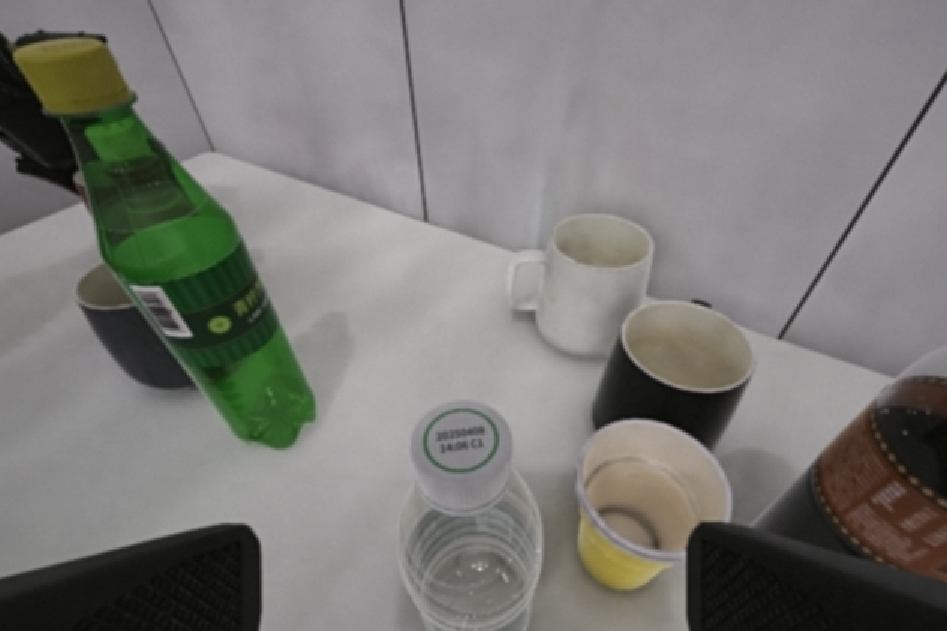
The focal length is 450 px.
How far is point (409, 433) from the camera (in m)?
0.346
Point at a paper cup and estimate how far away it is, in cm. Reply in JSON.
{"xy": [649, 471], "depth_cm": 26.5}
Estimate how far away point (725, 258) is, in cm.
39.6
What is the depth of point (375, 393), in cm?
37.3
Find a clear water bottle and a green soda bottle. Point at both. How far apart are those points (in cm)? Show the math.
Clear water bottle: pixel (481, 549), depth ≈ 14.7 cm
Green soda bottle: pixel (150, 248), depth ≈ 20.6 cm
Offset across the image ≈ 19.0 cm
Depth offset = 20.6 - 14.7 = 5.9 cm
Distance = √(offset across the image² + depth offset²) = √(19.0² + 5.9²) = 19.9 cm
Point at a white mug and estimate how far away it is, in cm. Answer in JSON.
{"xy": [580, 275], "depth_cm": 34.4}
